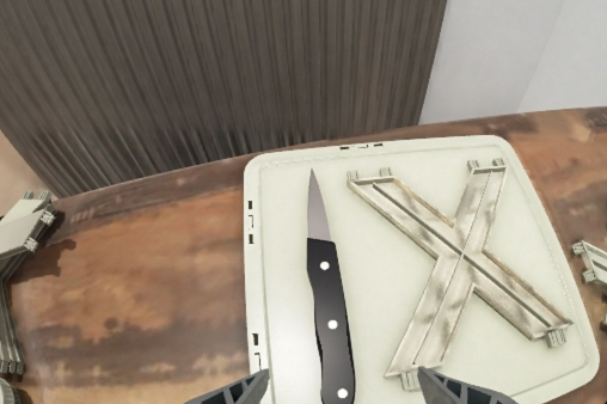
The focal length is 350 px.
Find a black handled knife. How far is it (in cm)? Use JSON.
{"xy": [341, 384], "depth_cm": 19.0}
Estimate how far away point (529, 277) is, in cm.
23.9
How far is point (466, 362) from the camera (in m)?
0.206
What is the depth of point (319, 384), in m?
0.201
